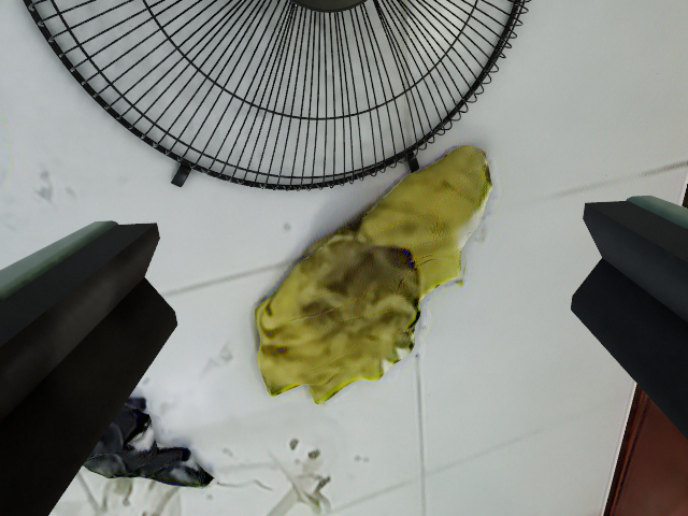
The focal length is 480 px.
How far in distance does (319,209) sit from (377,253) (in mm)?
73

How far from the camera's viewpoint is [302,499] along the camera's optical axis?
2.102 feet

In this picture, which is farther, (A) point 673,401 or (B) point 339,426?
(B) point 339,426

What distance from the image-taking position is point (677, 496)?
110.4 centimetres

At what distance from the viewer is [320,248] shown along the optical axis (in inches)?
18.88

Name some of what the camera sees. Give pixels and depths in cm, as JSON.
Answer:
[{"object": "yellow green rag", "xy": [342, 321], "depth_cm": 51.2}]

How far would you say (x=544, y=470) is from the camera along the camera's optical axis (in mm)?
813

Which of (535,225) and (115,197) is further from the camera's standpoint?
(535,225)

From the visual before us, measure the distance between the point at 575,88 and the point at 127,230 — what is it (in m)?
0.54

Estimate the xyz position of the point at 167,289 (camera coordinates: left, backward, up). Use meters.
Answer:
(0.166, -0.451, -0.030)

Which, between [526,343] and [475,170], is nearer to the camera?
[475,170]

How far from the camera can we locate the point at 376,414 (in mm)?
618

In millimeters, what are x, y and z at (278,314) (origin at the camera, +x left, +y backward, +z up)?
(65, -481, -57)

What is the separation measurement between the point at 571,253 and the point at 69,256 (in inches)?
24.84

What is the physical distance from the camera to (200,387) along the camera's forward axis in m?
0.51

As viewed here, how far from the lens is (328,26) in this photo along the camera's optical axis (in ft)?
1.31

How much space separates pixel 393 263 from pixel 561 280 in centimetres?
26.7

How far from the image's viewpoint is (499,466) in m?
0.76
